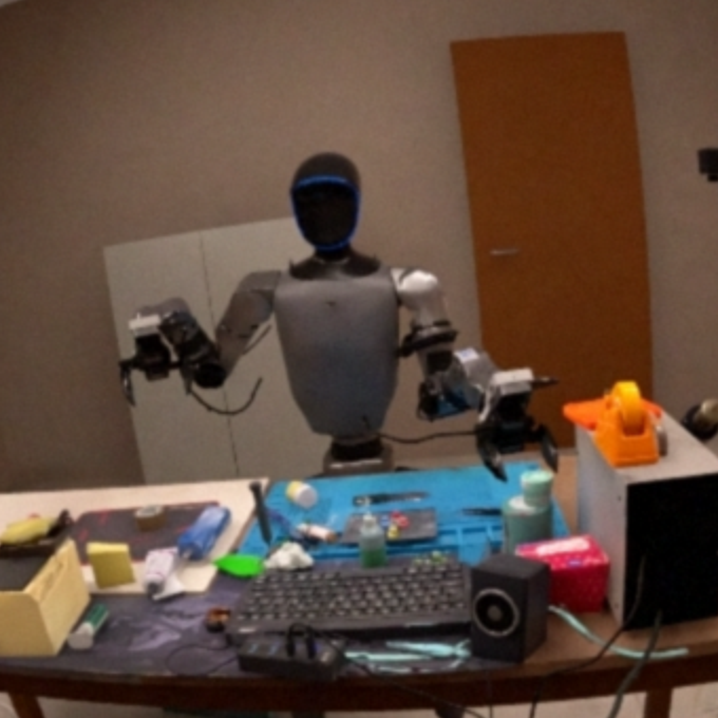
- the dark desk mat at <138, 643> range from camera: 75.0 cm
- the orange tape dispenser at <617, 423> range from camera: 66.9 cm
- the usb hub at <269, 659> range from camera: 66.5 cm
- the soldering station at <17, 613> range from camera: 71.6 cm
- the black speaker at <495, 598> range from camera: 64.3 cm
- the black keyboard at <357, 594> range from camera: 78.5 cm
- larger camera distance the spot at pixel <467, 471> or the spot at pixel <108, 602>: The spot at pixel <467, 471>
